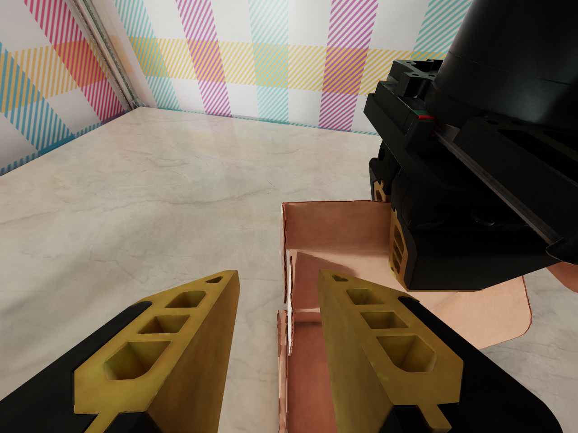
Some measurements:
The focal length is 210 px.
Q1. What is the distance between the camera and the point at [431, 219] in cm?
A1. 6.5 cm

Q2. What is the distance between the camera and the point at [301, 398] in cm?
A2. 18.3 cm

Q3. What is the distance between the camera and the point at [383, 131] in cm?
A3. 8.6 cm

Q4. What is the distance between the camera and the point at [542, 211] in cm?
A4. 3.5 cm

Q5. What is the distance between the camera and the point at [14, 109] in cm?
A5. 45.0 cm

Q6. What is the distance between the camera and the point at [312, 121] in cm?
A6. 57.5 cm

